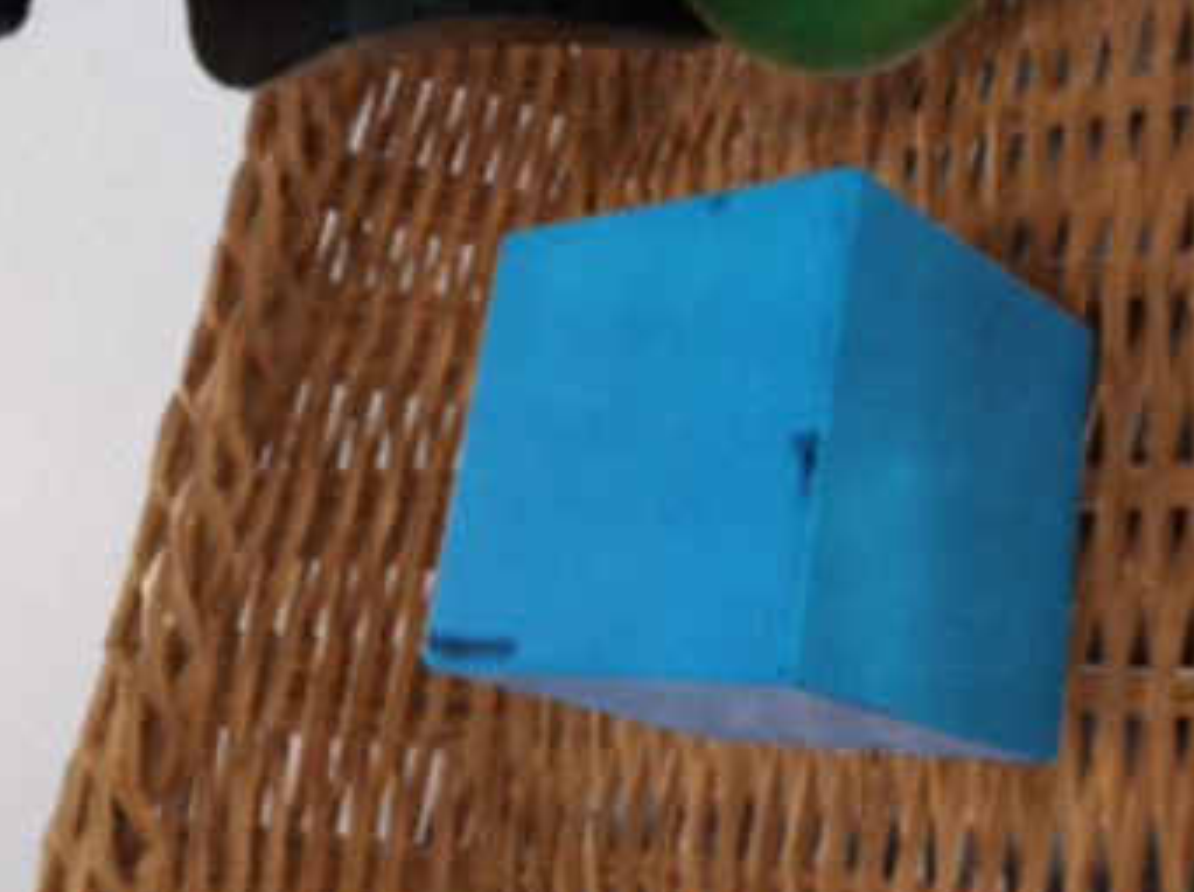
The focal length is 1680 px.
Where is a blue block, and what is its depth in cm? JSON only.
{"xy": [842, 547], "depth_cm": 15.4}
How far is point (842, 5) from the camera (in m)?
0.192
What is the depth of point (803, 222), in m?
0.162
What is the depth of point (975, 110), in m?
0.221
